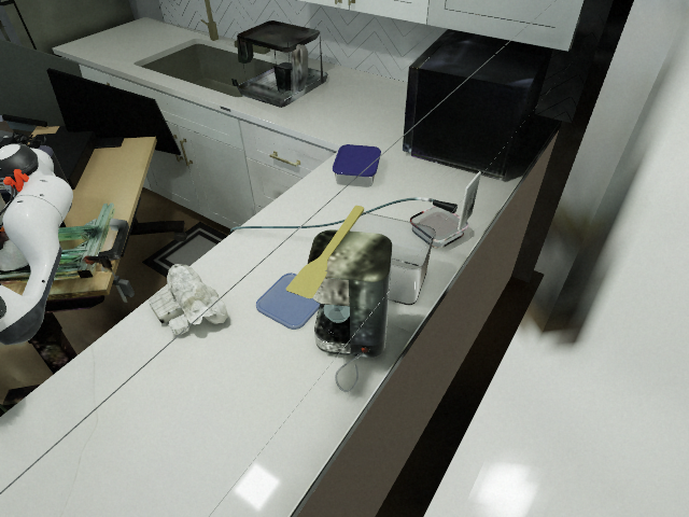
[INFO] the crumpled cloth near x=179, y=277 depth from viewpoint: 1.1 m
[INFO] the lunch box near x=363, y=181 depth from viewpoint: 1.5 m
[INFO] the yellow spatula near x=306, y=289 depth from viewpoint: 0.9 m
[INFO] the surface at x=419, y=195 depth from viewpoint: 1.5 m
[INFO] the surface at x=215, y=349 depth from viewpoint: 1.1 m
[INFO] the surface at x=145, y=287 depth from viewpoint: 2.5 m
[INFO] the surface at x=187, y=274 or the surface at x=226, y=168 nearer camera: the surface at x=187, y=274
